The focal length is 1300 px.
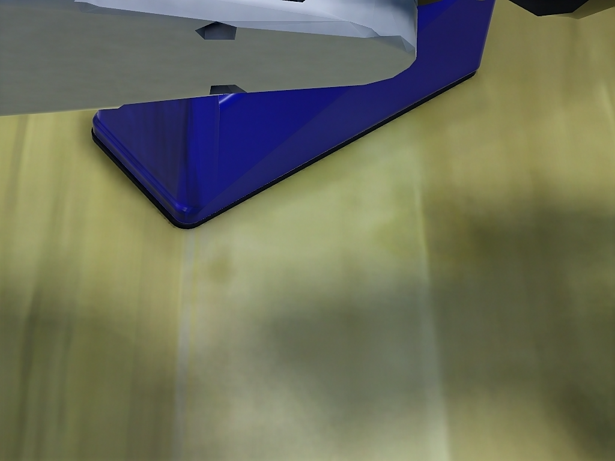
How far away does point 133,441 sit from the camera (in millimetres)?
396

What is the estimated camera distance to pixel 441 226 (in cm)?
46.2

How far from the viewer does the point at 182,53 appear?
22.7 centimetres

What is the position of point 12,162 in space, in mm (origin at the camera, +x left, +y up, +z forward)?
(106, 24, 467)

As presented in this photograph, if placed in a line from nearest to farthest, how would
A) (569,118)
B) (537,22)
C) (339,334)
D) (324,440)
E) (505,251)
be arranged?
(324,440), (339,334), (505,251), (569,118), (537,22)

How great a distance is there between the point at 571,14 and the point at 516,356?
0.18m

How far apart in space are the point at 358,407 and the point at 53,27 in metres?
0.22

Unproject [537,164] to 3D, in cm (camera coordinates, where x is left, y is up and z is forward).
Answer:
(-8.6, 2.5, 48.6)

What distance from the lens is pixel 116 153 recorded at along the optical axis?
46.7 centimetres

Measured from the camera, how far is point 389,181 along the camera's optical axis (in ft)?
1.56

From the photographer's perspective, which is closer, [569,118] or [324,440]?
[324,440]

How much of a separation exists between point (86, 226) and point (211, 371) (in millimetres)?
74

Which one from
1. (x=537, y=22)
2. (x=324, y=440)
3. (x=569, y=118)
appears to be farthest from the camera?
(x=537, y=22)

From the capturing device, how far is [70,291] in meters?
0.43

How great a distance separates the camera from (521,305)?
0.44m

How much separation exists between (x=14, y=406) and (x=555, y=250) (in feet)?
0.63

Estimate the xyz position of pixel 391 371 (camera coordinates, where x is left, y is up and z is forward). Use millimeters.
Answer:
(-27, -46, 420)

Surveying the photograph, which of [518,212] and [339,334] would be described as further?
[518,212]

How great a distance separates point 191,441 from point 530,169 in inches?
6.73

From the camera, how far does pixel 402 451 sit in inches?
15.78

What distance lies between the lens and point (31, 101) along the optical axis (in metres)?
0.25

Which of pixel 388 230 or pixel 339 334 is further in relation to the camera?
pixel 388 230

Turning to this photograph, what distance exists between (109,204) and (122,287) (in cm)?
3.7
